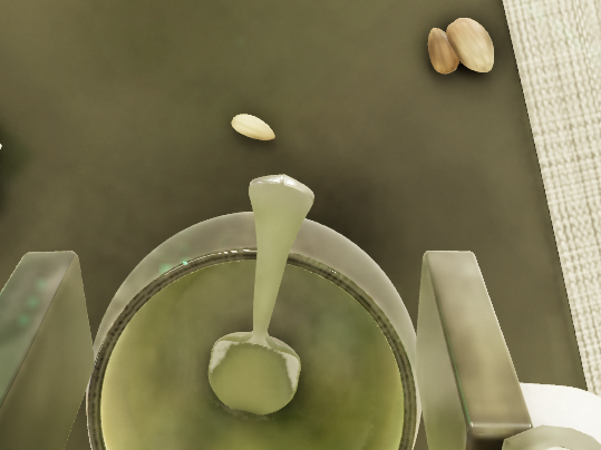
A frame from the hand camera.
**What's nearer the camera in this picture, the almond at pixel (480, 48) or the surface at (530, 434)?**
surface at (530, 434)

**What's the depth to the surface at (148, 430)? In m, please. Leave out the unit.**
0.289

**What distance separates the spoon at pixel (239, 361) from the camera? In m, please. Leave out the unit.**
0.305

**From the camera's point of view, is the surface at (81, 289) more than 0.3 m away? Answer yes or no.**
no

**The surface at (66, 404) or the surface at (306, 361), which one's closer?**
surface at (66, 404)

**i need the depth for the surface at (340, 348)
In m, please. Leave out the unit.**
0.317

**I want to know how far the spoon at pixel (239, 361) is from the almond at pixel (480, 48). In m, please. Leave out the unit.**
0.149

